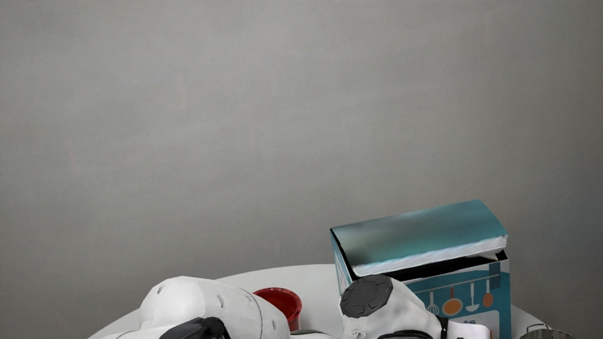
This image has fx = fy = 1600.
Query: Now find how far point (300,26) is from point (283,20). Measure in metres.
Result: 0.03m.
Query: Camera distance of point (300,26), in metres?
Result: 2.59m.
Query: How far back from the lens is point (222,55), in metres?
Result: 2.59m.
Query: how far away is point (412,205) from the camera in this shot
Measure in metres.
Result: 2.82m.
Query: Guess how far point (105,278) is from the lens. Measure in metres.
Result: 2.79m.
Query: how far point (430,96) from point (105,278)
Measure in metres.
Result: 0.65m.
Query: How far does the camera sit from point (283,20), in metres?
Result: 2.57m.
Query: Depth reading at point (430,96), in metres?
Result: 2.70m.
